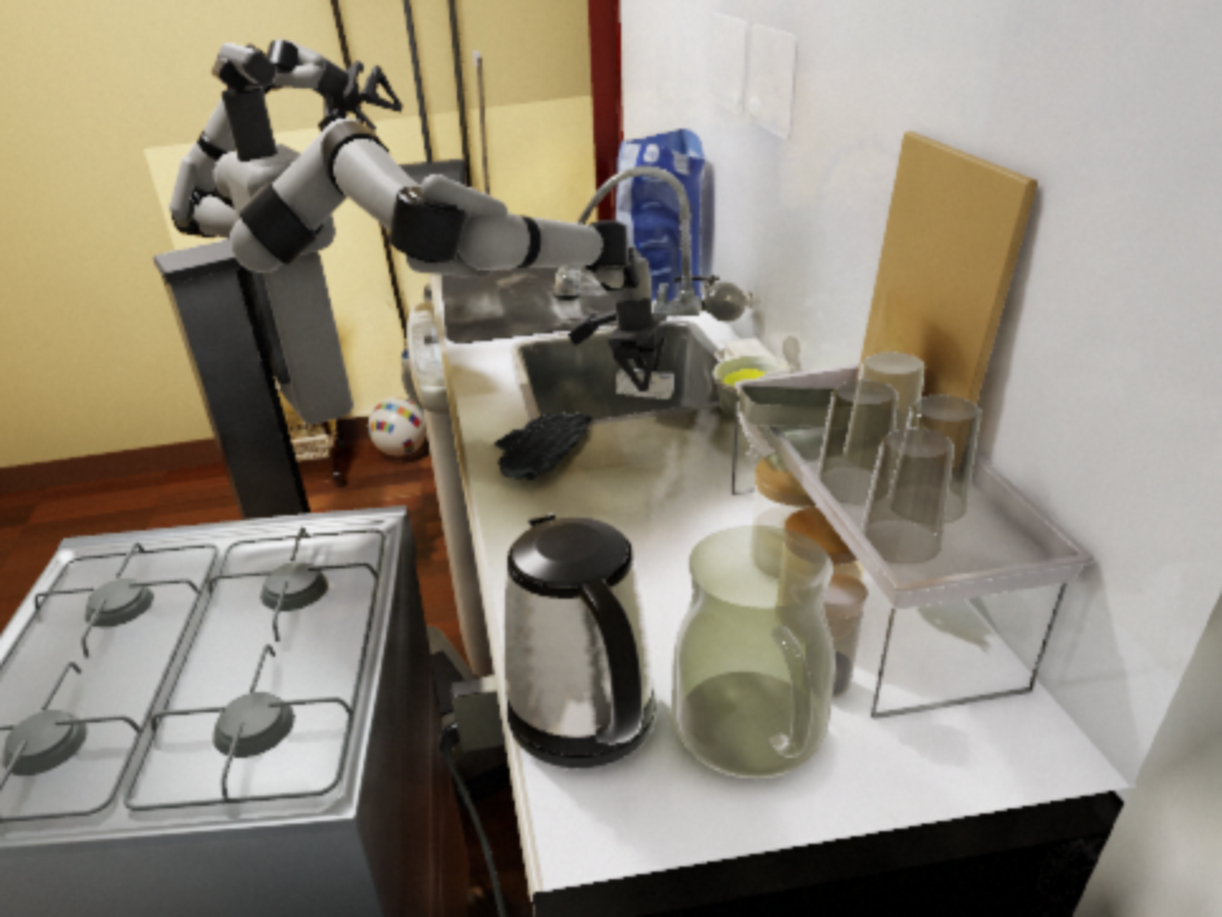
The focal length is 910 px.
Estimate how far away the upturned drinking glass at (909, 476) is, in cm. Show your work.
Real size ≈ 12.5 cm
Edges: (897, 562), (916, 429)
Size in pixels = √((916 - 897)² + (562 - 429)²) = 134 px
Distance = focal length · real size / size in pixels = 910 · 12.5 / 134 = 84.9 cm
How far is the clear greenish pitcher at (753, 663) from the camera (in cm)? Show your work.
Real size ≈ 22.7 cm
Edges: (753, 525), (753, 777)
Size in pixels = 777 - 525 = 252 px
Distance = focal length · real size / size in pixels = 910 · 22.7 / 252 = 82.0 cm
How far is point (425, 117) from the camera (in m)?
2.853
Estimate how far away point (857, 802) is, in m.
0.824
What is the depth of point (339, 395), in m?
1.537
